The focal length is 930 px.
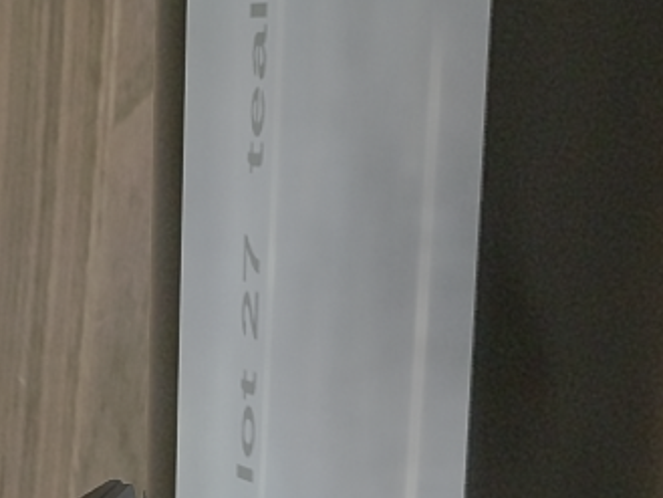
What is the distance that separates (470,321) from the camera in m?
0.132

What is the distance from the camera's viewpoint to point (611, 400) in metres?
0.140

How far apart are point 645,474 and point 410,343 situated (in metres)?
0.046

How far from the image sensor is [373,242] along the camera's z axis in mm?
132

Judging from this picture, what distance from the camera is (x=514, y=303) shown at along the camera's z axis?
0.133 meters

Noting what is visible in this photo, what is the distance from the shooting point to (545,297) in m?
0.133

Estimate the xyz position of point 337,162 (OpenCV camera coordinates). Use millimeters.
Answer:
(1, -12, 131)

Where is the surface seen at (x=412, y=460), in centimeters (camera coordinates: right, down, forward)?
(1.2, 3.0, 13.6)

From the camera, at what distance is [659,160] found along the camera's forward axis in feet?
0.454

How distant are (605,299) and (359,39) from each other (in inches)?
2.06

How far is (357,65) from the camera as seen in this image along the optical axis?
129mm

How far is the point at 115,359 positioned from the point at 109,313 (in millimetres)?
13

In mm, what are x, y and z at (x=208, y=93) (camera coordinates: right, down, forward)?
(-19, -24, 143)

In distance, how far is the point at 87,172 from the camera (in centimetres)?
25.5

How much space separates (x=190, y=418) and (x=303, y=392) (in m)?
0.025

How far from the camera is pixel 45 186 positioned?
10.20 inches
